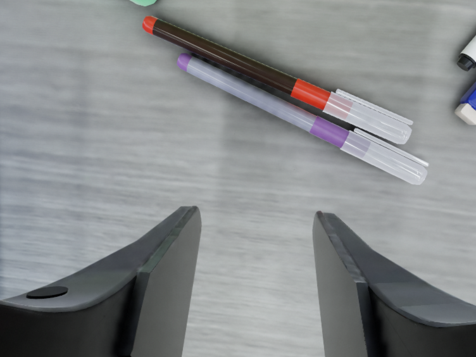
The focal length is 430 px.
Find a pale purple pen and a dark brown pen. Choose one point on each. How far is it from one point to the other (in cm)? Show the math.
Pale purple pen: at (296, 116), depth ≈ 21.8 cm
Dark brown pen: at (245, 66), depth ≈ 21.6 cm
Gap in the image plane ≈ 3.5 cm
Depth gap = 21.8 - 21.6 = 0.2 cm
Straight-line distance = √(gap in the image plane² + depth gap²) = √(3.5² + 0.2²) = 3.5 cm
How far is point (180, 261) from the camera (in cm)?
11.8
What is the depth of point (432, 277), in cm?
23.6
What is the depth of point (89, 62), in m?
0.234
